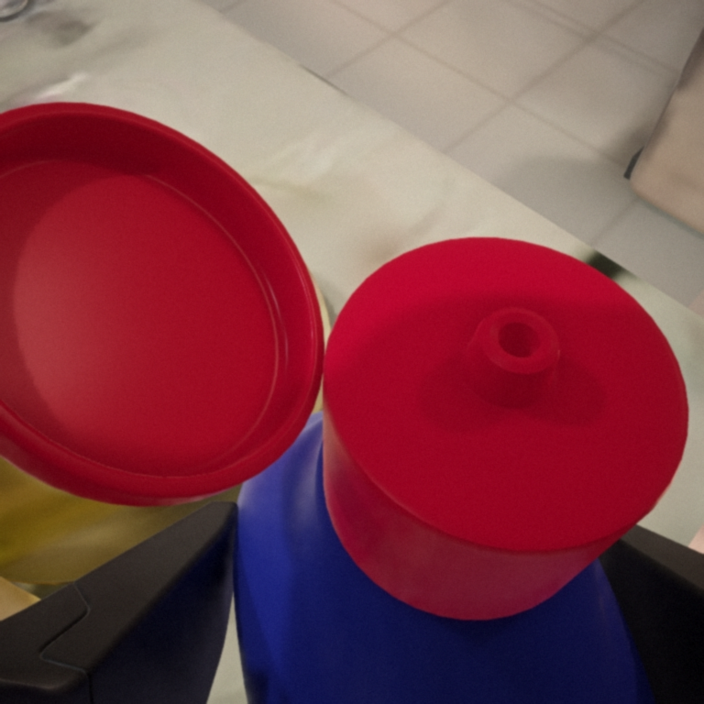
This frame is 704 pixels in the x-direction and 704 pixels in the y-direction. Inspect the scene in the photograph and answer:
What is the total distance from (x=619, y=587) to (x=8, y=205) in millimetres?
86

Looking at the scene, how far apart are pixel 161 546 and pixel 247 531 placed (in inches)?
0.46

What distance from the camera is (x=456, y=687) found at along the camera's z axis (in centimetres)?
5.9

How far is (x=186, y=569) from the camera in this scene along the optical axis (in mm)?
78

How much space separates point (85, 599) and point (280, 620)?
2.1 cm

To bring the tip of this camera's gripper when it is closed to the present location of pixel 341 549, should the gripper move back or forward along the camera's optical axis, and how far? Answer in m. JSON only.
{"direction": "back", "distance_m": 0.048}

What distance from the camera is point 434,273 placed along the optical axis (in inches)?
2.05

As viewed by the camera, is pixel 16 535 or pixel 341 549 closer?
pixel 341 549

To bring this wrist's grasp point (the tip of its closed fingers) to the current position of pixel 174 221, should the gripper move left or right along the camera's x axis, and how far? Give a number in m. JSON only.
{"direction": "left", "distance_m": 0.020}

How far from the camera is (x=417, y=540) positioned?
4.4 centimetres

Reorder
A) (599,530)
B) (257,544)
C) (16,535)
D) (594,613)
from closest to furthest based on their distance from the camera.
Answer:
(599,530) < (594,613) < (257,544) < (16,535)

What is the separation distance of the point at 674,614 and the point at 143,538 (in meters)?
0.260

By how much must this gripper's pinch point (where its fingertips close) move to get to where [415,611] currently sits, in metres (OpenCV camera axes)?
(-0.001, -0.007, -0.050)

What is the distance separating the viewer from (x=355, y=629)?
2.44 inches

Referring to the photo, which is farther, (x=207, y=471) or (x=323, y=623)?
(x=323, y=623)

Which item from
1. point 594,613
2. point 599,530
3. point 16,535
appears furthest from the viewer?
point 16,535

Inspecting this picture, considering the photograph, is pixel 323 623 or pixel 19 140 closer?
pixel 19 140

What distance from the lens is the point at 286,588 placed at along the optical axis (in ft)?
0.253

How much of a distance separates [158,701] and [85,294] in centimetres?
4.9

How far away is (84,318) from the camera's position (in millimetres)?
42

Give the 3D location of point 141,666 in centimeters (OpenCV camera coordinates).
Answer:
(-2.0, 3.1, 6.6)

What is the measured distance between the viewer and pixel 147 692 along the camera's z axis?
0.068 m

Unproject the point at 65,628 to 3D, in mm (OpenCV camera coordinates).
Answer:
(-26, 25, 62)

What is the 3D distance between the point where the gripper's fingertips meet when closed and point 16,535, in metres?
0.254

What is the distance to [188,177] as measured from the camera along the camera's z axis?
0.051 metres

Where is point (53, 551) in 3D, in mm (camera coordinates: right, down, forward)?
(-130, 87, 295)

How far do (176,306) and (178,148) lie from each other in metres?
0.012
